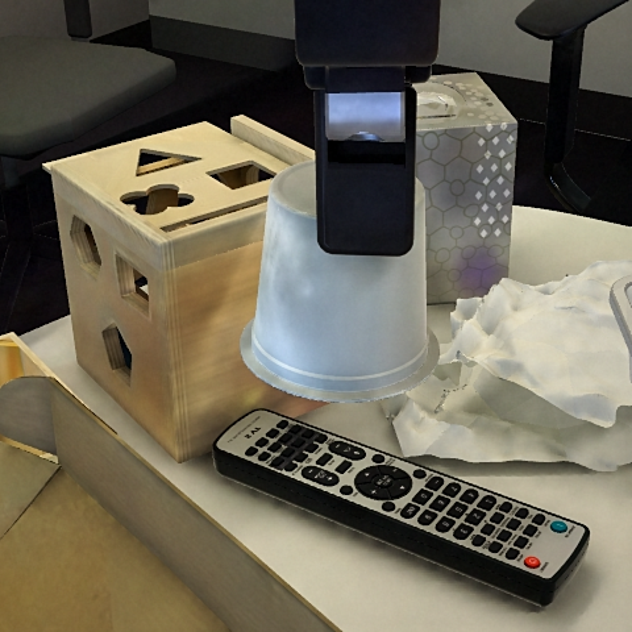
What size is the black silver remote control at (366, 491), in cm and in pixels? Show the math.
True size ≈ 20.6 cm
Opposite edges: (218, 436), (577, 571)
Apparent size = √((577 − 218)² + (571 − 436)²) = 384 px
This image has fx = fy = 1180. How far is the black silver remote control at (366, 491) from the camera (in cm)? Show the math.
Depth = focal length × true size ÷ apparent size = 1180 × 20.6 ÷ 384 = 63.3 cm
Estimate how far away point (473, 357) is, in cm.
67.9
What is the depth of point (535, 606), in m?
0.568
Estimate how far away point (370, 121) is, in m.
0.240
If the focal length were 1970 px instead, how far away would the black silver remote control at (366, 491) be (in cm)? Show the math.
Depth = focal length × true size ÷ apparent size = 1970 × 20.6 ÷ 384 = 105.7 cm
